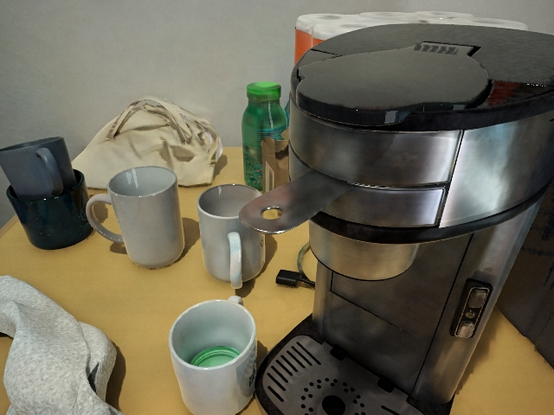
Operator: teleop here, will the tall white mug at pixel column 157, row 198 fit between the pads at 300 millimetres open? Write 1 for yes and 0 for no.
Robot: 1
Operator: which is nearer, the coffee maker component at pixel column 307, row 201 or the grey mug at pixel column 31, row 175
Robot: The coffee maker component
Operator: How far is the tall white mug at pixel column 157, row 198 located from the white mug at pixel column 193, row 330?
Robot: 179 millimetres
